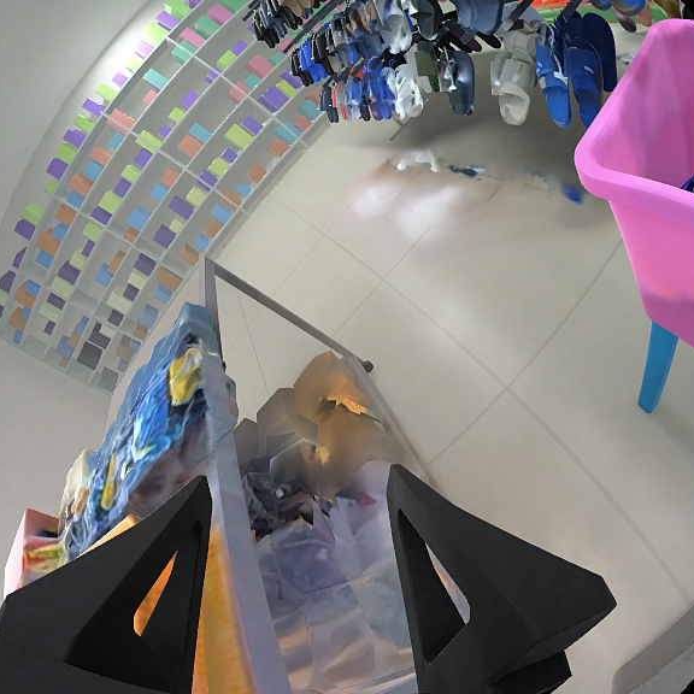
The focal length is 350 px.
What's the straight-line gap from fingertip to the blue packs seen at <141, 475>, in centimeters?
Close to 35.6 cm.
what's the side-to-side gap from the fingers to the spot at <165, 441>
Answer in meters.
Close to 0.157 m left.
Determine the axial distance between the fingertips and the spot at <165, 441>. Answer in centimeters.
Approx. 23.1 cm.
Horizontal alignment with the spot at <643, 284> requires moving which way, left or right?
For the spot at <643, 284>, it's right.
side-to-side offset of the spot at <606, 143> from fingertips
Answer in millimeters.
298 mm right, approximately.
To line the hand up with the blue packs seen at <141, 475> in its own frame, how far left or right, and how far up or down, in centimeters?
Shift 19.4 cm left and 21.0 cm down.
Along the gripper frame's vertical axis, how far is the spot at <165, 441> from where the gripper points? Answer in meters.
Shift 0.169 m down.
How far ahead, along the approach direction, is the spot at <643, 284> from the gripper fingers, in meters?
About 0.187 m along the axis.
